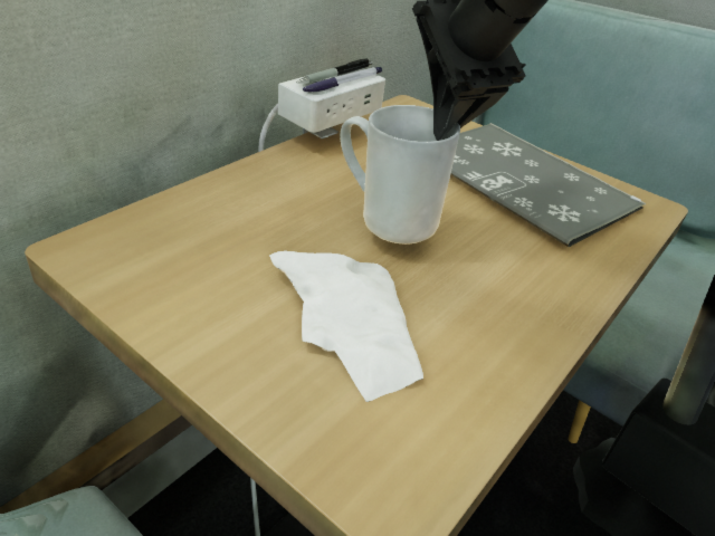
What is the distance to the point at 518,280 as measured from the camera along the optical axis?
0.62 meters

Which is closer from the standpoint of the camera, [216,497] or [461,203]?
[461,203]

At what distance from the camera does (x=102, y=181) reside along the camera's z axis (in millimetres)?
733

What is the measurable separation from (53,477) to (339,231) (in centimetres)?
59.6

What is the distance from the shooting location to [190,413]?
1.558ft

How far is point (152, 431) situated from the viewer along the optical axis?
1009 millimetres

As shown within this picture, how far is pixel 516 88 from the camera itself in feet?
4.47

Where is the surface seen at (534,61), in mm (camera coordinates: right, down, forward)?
(394, -458, 1314)

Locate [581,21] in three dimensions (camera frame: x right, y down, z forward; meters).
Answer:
(0.465, -0.511, 1.226)

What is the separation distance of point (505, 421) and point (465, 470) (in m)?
0.06

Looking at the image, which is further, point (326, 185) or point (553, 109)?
point (553, 109)

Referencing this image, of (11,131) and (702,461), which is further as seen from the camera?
(11,131)

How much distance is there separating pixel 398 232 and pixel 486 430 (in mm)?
223

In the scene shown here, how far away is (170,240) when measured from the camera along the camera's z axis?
616mm

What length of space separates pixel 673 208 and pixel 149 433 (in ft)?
2.89

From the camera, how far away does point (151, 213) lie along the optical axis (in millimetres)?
651

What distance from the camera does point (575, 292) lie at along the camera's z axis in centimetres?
61.6

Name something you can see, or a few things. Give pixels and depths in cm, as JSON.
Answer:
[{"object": "white mug", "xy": [400, 178], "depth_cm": 56.5}, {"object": "white crumpled sheet", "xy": [358, 312], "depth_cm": 53.7}, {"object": "gray snowflake-patterned slab", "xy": [507, 179], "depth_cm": 77.2}, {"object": "white power strip", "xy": [314, 113], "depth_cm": 74.8}, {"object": "black pen", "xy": [353, 65], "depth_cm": 81.7}, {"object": "purple pen", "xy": [321, 84], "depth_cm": 75.7}]
